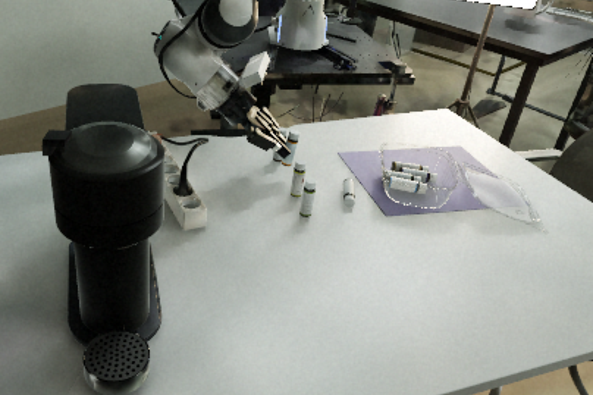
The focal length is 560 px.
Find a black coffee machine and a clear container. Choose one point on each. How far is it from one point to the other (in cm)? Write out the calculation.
Black coffee machine: pixel (122, 198), depth ≈ 63.4 cm
Clear container: pixel (480, 185), depth ≈ 117.5 cm
Offset across the image ≈ 65.7 cm
Depth offset = 117.5 - 63.4 = 54.1 cm
Total distance = sqrt(offset across the image^2 + depth offset^2) = sqrt(65.7^2 + 54.1^2) = 85.1 cm
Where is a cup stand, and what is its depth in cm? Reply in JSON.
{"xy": [109, 388], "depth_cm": 71.3}
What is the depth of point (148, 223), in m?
0.678
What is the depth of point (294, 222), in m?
1.081
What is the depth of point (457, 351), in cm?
82.8
